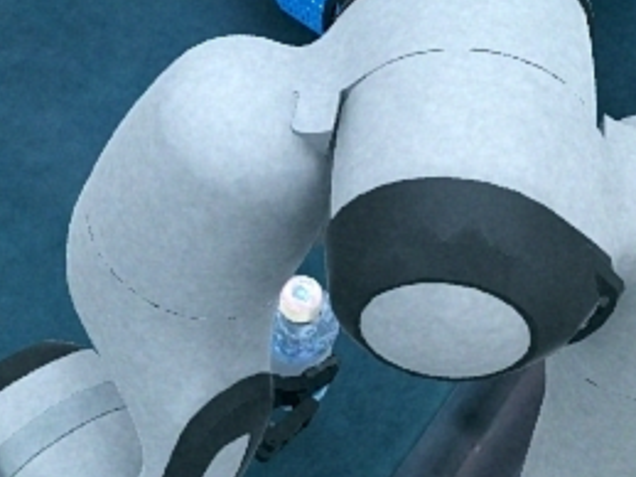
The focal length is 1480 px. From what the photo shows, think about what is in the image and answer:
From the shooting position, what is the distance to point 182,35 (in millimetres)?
1427

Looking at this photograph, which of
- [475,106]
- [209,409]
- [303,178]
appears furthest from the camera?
[209,409]

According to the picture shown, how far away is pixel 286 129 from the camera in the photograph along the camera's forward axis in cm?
63.3

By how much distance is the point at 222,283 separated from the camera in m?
0.673

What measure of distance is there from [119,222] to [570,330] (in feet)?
0.688

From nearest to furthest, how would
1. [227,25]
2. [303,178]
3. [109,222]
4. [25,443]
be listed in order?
[303,178], [109,222], [25,443], [227,25]

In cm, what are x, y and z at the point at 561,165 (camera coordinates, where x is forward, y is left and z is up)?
(59.3, -9.6, 2.9)

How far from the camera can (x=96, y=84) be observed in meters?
1.396

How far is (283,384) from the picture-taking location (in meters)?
1.100

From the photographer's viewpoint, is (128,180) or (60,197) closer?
(128,180)

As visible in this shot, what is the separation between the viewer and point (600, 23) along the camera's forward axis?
145.8 centimetres

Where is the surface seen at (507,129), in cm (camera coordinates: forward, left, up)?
(58.6, -7.4, 4.3)

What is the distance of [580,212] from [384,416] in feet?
2.253

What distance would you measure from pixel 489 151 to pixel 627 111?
34.18 inches

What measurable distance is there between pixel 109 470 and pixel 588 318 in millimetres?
367

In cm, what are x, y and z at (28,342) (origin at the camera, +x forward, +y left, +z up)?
(127.3, 25.1, -9.1)

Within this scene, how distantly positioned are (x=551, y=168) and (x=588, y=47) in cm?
8.6

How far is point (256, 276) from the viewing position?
67.5cm

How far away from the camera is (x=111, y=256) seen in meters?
0.686

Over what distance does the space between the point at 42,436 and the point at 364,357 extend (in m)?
0.456

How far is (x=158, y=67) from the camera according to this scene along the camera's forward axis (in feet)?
4.621

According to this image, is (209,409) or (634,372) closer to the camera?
(634,372)

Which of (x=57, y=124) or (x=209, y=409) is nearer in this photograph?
(x=209, y=409)
